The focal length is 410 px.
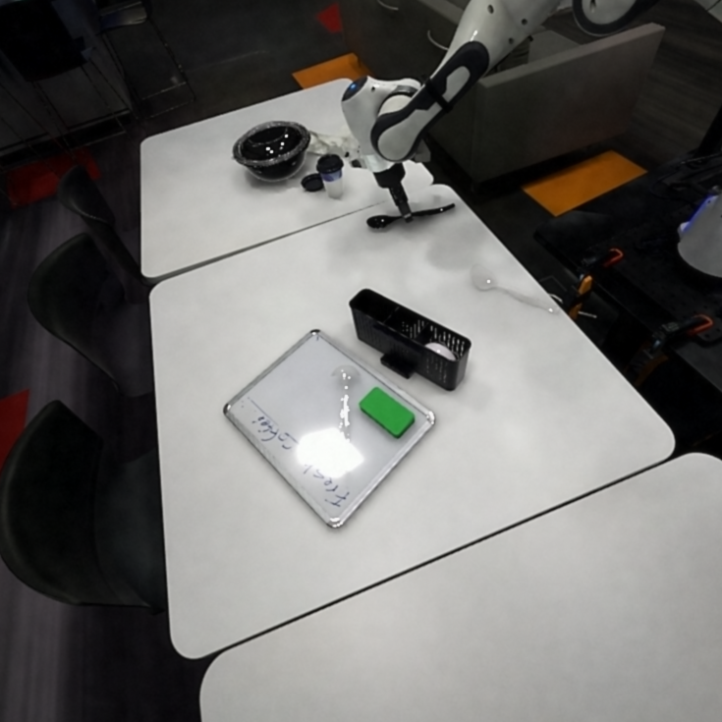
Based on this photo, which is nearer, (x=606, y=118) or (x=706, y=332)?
(x=706, y=332)

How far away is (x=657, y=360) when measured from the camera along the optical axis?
80.1 cm

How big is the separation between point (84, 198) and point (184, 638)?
1.574 m

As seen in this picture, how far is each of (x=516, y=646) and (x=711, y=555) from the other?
327 millimetres

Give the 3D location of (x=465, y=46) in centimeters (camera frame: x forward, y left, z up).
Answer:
(67.1, -17.2, 51.9)

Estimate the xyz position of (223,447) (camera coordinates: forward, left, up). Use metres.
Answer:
(0.823, 0.280, -0.176)

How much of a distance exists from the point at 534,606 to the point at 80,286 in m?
1.435

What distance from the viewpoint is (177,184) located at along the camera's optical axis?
1423mm

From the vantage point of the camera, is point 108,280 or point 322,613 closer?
point 322,613

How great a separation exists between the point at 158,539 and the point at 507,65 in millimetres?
2237

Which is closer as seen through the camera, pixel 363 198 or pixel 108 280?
pixel 363 198

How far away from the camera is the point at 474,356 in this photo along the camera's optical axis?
0.860 meters

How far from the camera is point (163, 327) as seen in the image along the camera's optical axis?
1.038 m

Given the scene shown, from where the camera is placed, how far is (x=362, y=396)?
830 millimetres

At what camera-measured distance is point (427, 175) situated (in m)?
1.247

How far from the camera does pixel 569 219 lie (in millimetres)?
995

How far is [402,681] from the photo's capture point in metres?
0.577
